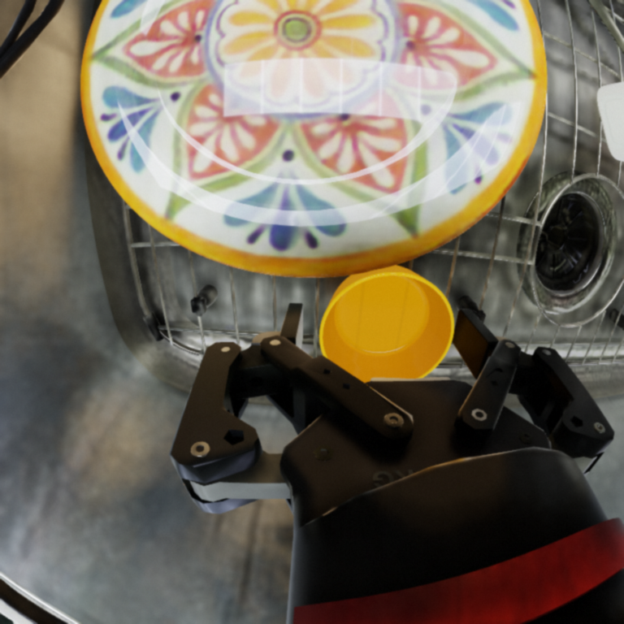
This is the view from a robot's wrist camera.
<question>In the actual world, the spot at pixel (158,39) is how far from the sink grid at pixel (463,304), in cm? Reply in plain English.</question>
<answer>Straight-line distance, the spot at pixel (158,39) to the sink grid at pixel (463,304): 25.7 centimeters.</answer>
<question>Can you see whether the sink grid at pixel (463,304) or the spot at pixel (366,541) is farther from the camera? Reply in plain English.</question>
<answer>Of the pair the sink grid at pixel (463,304) and the spot at pixel (366,541), the one farther out is the sink grid at pixel (463,304).</answer>
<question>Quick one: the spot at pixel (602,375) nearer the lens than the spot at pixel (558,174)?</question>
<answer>No</answer>
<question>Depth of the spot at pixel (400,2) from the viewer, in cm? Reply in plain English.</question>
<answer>Measured from the camera, the spot at pixel (400,2) is 9.2 centimeters away.</answer>
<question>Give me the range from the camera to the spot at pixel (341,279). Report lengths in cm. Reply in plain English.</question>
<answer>Along the camera's viewing axis, the spot at pixel (341,279) is 20.3 centimeters out.</answer>
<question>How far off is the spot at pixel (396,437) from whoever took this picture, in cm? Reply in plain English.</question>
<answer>The depth at the spot at pixel (396,437) is 6.9 centimeters.</answer>
